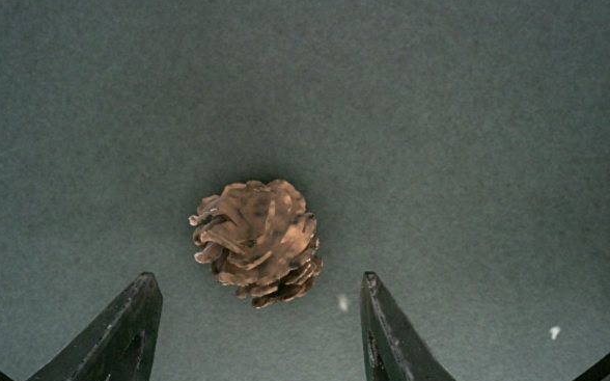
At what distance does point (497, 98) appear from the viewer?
0.491 feet

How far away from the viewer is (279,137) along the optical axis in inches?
5.83

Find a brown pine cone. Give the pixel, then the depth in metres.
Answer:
(258,249), 0.121 metres

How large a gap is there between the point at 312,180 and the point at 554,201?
96mm

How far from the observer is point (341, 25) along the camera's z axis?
0.480 feet

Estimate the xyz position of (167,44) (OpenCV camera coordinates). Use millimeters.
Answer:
(-53, -56, 145)

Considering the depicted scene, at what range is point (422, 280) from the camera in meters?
0.153

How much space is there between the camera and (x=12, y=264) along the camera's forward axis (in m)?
0.148

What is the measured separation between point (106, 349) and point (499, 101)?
15.3cm

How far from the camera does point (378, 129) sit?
0.149 meters

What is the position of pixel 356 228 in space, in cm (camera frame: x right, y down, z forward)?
(2.0, 1.5, 15.1)

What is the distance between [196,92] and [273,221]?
6.1cm

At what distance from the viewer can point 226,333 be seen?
0.498ft

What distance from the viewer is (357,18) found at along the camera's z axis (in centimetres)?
14.6

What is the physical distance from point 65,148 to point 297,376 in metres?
0.128
